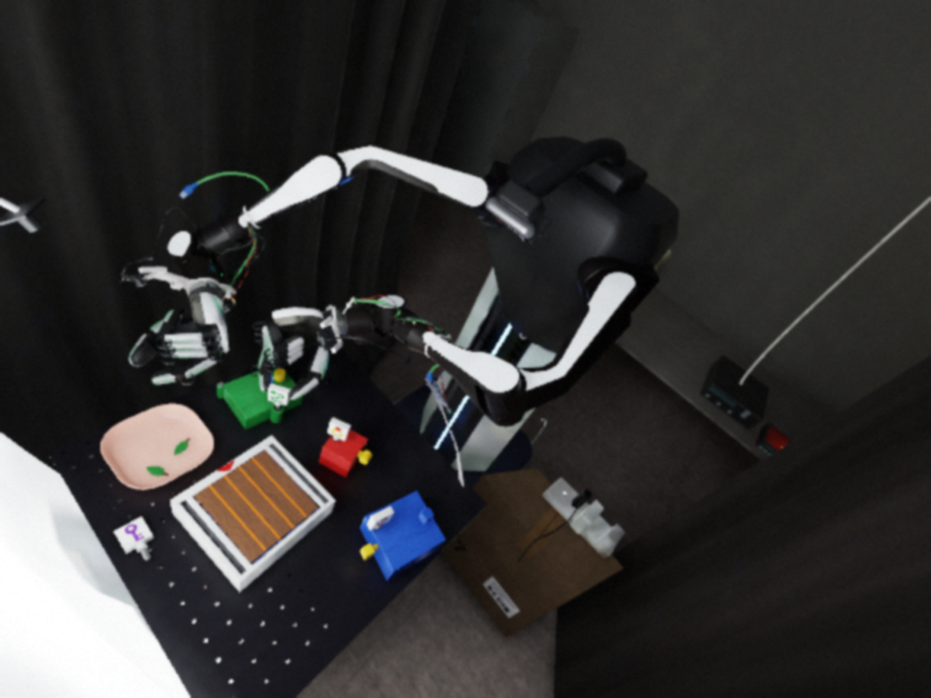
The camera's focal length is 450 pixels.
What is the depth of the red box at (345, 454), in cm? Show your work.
Real size ≈ 7.5 cm
Edge pixels: (335, 471), (358, 433)
Size in the image = √((358 − 335)² + (471 − 433)²) = 44 px
Distance from the camera = focal length × real size / size in the image = 450 × 7.5 / 44 = 76.7 cm
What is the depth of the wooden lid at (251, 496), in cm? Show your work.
Real size ≈ 13.2 cm
Edge pixels: (231, 472), (284, 536)
Size in the image = √((284 − 231)² + (536 − 472)²) = 83 px
Distance from the camera = focal length × real size / size in the image = 450 × 13.2 / 83 = 71.6 cm
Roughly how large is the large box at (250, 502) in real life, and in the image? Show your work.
Real size ≈ 16.2 cm
Edge pixels: (221, 468), (289, 548)
Size in the image = √((289 − 221)² + (548 − 468)²) = 105 px
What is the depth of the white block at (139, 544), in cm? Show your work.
Real size ≈ 6.0 cm
Edge pixels: (127, 523), (148, 559)
Size in the image = √((148 − 127)² + (559 − 523)²) = 42 px
Distance from the camera = focal length × real size / size in the image = 450 × 6.0 / 42 = 64.3 cm
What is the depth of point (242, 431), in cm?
79.2
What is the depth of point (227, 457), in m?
0.753
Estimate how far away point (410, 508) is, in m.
0.756
